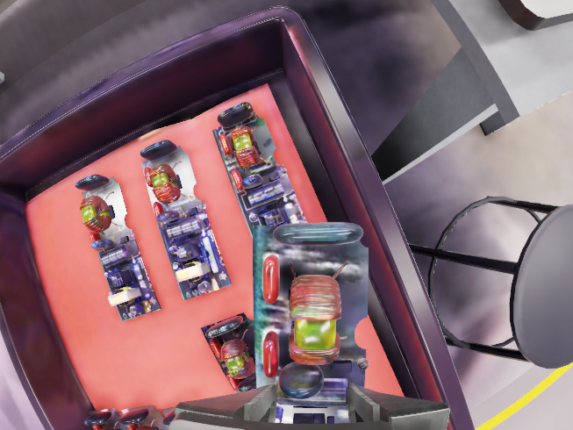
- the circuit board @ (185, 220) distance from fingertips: 235 mm.
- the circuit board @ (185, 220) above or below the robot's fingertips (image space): Above.
